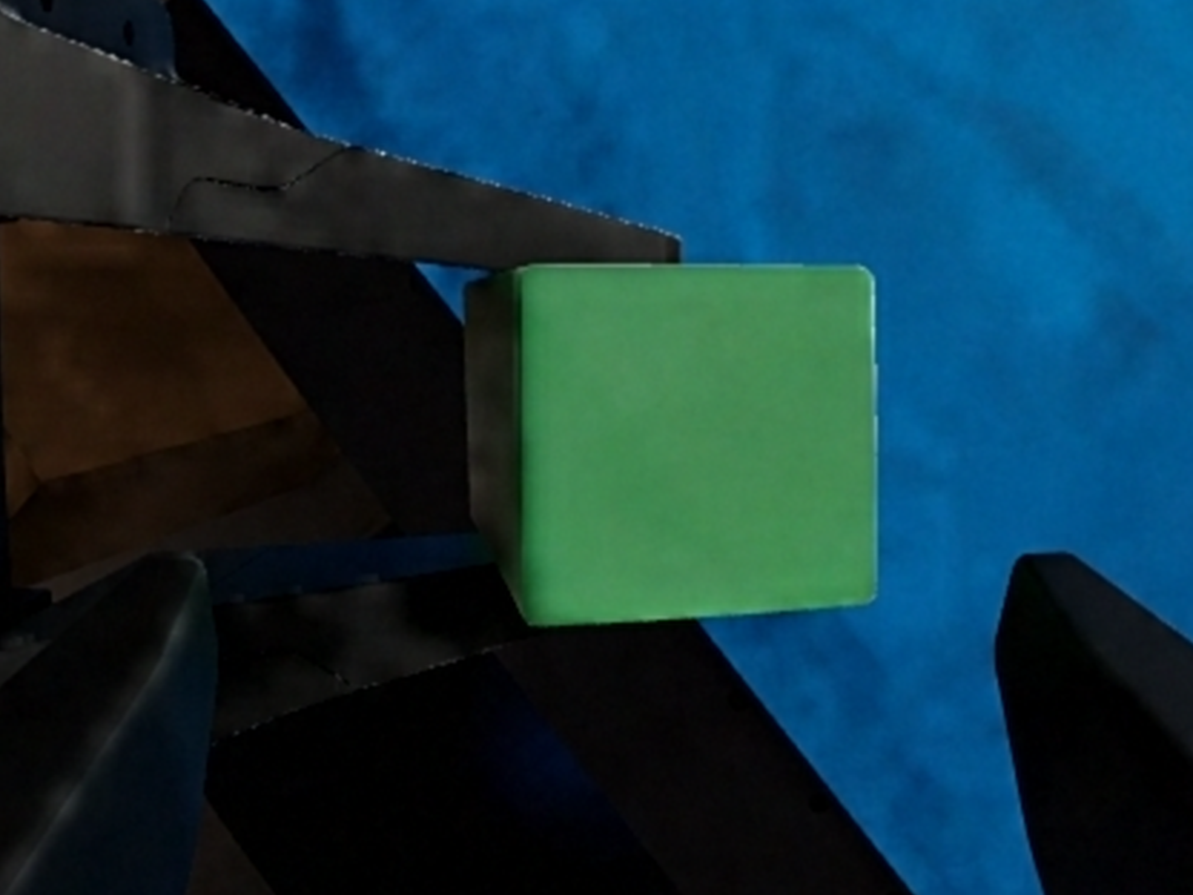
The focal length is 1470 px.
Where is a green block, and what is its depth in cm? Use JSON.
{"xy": [738, 394], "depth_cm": 11.4}
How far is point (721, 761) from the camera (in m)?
0.321
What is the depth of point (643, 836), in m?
0.329
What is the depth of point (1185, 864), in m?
0.075
